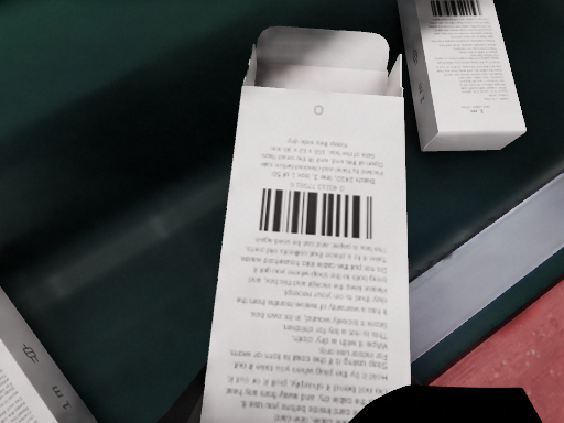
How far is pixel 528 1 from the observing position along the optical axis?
296 millimetres

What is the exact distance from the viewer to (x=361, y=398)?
9.8 cm

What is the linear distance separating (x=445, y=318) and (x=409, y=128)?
14.3cm

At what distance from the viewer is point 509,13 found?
0.959ft

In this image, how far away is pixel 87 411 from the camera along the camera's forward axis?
19.9 centimetres

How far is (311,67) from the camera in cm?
15.0

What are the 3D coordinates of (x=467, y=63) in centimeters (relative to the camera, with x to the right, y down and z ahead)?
(13.6, -10.9, 24.2)

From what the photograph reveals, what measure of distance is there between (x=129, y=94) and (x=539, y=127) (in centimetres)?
32.6

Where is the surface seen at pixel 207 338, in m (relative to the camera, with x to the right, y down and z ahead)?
(-0.048, 0.083, 0.215)

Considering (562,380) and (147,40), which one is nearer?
(562,380)

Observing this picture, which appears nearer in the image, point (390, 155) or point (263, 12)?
point (390, 155)

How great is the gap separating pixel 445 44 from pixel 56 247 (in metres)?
0.315

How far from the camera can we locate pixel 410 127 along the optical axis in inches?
10.22

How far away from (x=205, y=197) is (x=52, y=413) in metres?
0.150

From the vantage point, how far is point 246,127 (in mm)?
122

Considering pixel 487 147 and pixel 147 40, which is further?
pixel 147 40

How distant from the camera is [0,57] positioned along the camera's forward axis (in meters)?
0.267
